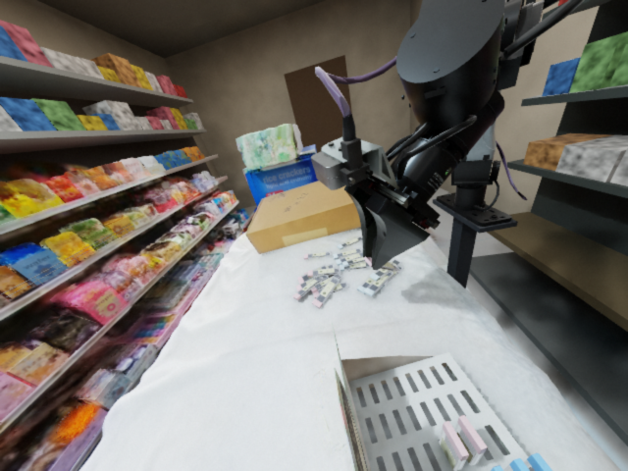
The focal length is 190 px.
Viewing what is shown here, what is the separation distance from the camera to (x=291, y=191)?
0.739 metres

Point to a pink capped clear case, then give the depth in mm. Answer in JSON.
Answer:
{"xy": [323, 294], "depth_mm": 374}

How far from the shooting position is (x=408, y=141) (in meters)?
0.156

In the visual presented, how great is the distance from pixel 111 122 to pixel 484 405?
2096 millimetres

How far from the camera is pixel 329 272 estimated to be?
42.1cm

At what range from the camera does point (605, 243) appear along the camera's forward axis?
87.5 centimetres

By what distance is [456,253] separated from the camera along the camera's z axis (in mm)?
589

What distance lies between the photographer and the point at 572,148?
0.782m

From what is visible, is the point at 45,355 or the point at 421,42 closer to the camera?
the point at 421,42

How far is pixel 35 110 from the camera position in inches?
36.94

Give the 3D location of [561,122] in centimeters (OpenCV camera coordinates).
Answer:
(125.5, -57.4, 96.6)

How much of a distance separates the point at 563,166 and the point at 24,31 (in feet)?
8.614

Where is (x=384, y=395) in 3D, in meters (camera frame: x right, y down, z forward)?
(0.074, 0.169, 0.200)

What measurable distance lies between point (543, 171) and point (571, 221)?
0.362 m

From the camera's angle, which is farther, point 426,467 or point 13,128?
point 13,128

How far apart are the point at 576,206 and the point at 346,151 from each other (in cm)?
154.0

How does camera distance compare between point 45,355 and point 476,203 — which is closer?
point 476,203

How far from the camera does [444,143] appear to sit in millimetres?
178
